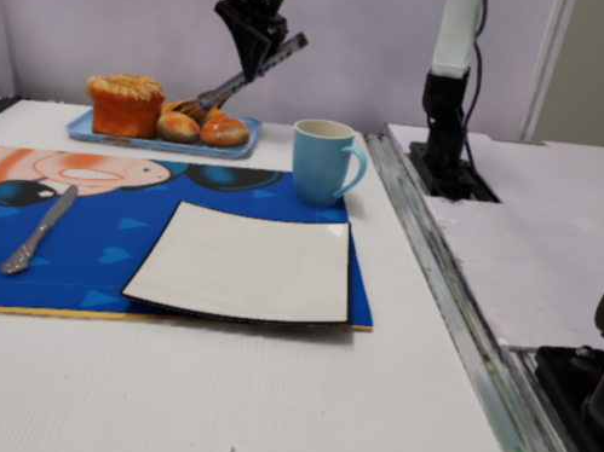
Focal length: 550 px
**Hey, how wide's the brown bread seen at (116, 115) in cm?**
To grasp the brown bread seen at (116, 115), the gripper must open about 10.5 cm.

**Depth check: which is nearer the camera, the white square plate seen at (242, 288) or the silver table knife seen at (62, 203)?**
Comparing how far the white square plate seen at (242, 288) and the silver table knife seen at (62, 203) are from the camera, the nearer is the white square plate.

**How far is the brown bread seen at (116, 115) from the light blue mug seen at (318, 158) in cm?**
The segment joining the brown bread seen at (116, 115) and the light blue mug seen at (318, 158) has a length of 36.9 cm.

